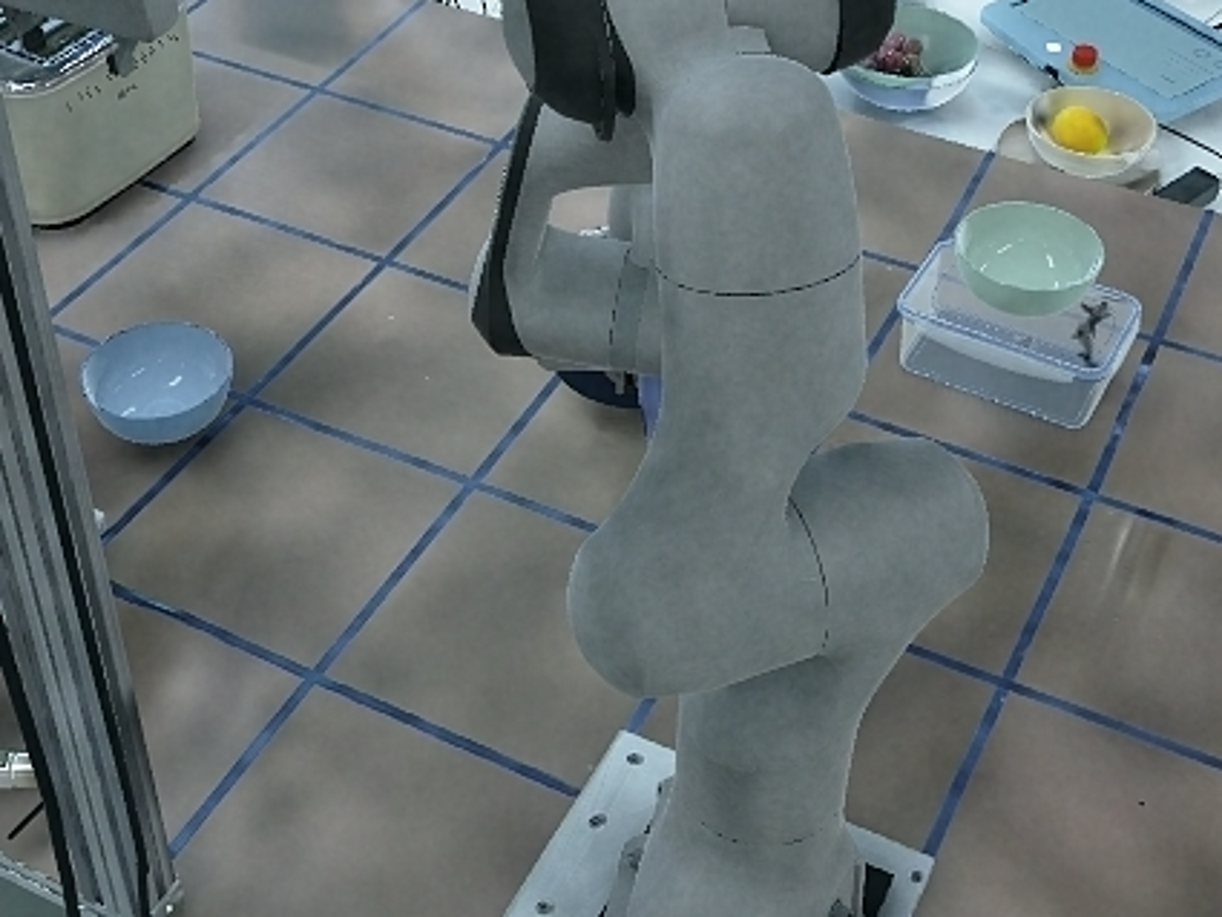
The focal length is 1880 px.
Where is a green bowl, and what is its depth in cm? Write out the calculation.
Pixel: (1048, 254)
Edge pixels: (958, 260), (1103, 260)
Apparent size = 1103 - 958 = 145 px
Actual size ≈ 13.8 cm
Distance from the camera = focal length * actual size / apparent size = 1880 * 13.8 / 145 = 178.9 cm
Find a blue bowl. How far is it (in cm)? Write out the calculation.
Pixel: (153, 401)
Edge pixels: (80, 382), (229, 382)
Apparent size = 229 - 80 = 149 px
Actual size ≈ 13.8 cm
Distance from the camera = focal length * actual size / apparent size = 1880 * 13.8 / 149 = 174.1 cm
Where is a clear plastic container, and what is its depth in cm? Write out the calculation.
Pixel: (915, 346)
Edge pixels: (903, 347), (1098, 403)
Apparent size = sqrt((1098 - 903)^2 + (403 - 347)^2) = 203 px
Actual size ≈ 18.3 cm
Distance from the camera = focal length * actual size / apparent size = 1880 * 18.3 / 203 = 169.5 cm
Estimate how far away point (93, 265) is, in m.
1.883
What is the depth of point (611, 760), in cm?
139.5
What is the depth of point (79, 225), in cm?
193.6
